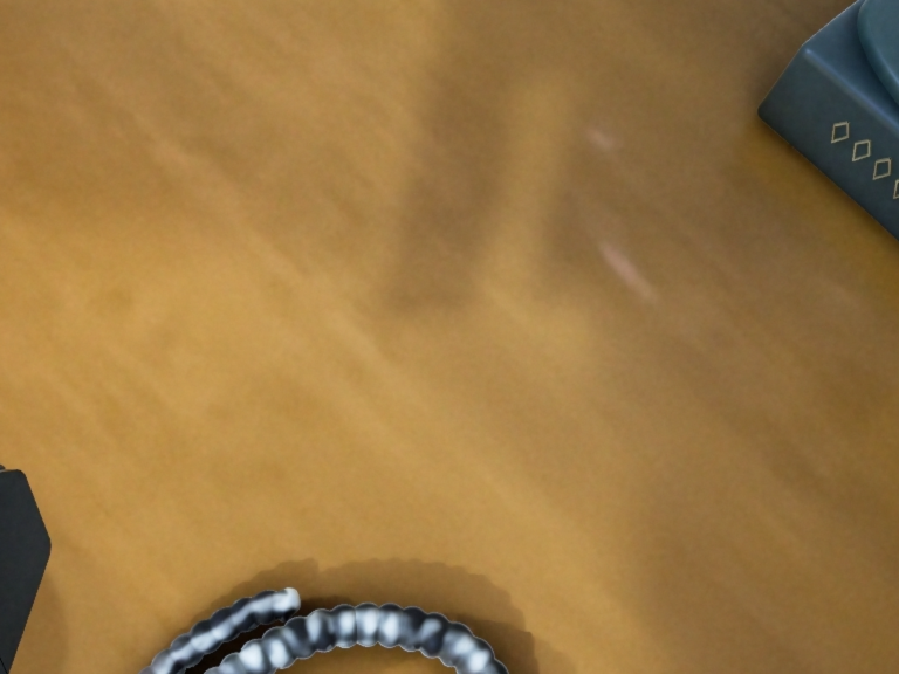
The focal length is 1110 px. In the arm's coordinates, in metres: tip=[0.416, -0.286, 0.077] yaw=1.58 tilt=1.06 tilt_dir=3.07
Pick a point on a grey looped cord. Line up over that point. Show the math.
Grey looped cord: pixel (258, 609)
Where the gripper would land: (387, 632)
Error right in the picture ≈ -0.027 m
Error up in the picture ≈ 0.005 m
Picture right, in the arm's axes = (cos(yaw), sin(yaw)) = (cos(1.58), sin(1.58)) = (-0.009, 1.000)
Picture up, in the arm's axes = (-sin(yaw), cos(yaw)) = (-1.000, -0.009)
Move = error right × picture right + error up × picture up = -0.027 × (-0.009, 1.000) + 0.005 × (-1.000, -0.009) = (-0.005, -0.027) m
Goal = tip + move = (0.416, -0.286) + (-0.005, -0.027) = (0.411, -0.313) m
Distance to move = √((-0.005)² + (-0.027)²) = 0.027 m
Lined up before moving (within 0.02 m)? 0.027 ≥ 0.02, so no
